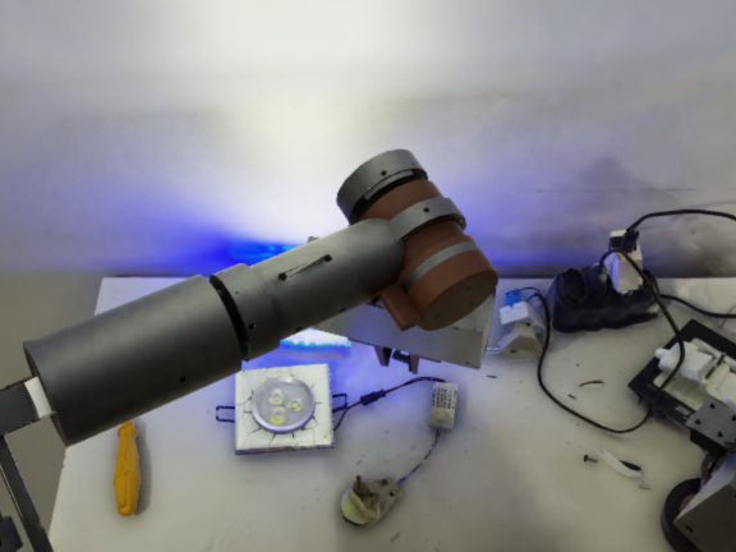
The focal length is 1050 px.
1. camera to the yellow handled screwdriver @ (130, 479) distance pls
Give it in millimetres. Just the number.
870
2. Which is the more distant of point (396, 484) and point (36, 544)?
point (396, 484)
3. Depth of the white driver box @ (444, 419) from the viewer (millimetres)? Just the number.
902
4. At what distance from the camera does the unlit square spotlight @ (263, 400) appear (millimetres)? Just the number.
916
5. Give me the range from the camera to point (487, 275). Give it in millimetres. Just the number.
597
6. Is the white plug @ (718, 376) nearer to the point the photo was taken from than point (300, 312)? Return a boolean.
false
7. What's the 3D distance the yellow handled screwdriver @ (130, 479) to the unlit square spotlight @ (263, 400) (millimetres)? Just the number.
129
8. Pick the farther one: point (447, 334) or point (173, 300).
point (447, 334)
